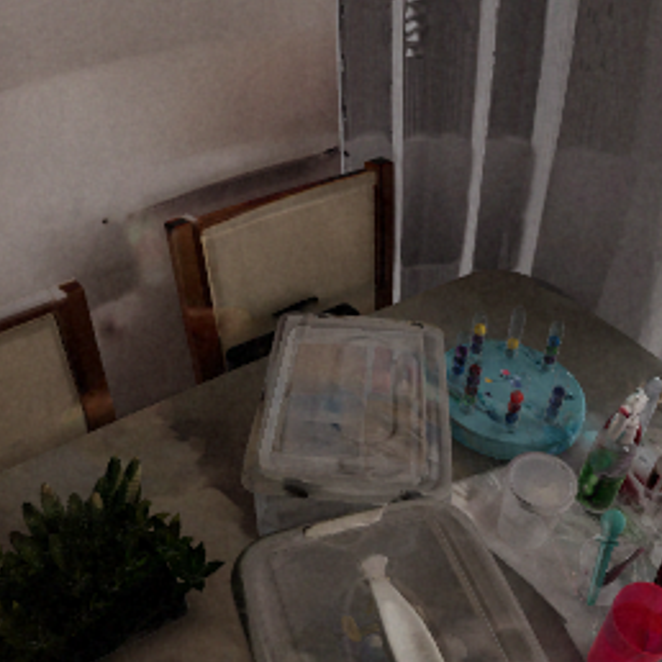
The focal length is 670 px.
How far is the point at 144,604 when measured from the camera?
494mm

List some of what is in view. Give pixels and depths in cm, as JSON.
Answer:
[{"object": "pink plastic cup", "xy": [637, 617], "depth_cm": 47.5}, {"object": "green plant", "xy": [91, 609], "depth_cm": 46.3}]

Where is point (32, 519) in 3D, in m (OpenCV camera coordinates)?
(-0.243, 0.149, 0.491)

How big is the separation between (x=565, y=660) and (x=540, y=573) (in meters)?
0.09

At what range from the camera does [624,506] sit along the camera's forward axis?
25.25 inches

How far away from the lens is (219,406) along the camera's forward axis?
749 mm

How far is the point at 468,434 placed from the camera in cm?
69.6

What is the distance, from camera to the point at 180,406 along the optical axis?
0.75 meters

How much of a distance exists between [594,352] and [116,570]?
0.66 metres

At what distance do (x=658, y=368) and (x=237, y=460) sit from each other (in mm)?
566

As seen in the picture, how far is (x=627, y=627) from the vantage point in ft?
1.53

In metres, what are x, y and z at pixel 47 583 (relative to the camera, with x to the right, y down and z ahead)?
(-0.240, 0.211, 0.503)

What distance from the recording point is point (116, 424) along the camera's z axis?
2.367 ft

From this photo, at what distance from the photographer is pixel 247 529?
61.1cm
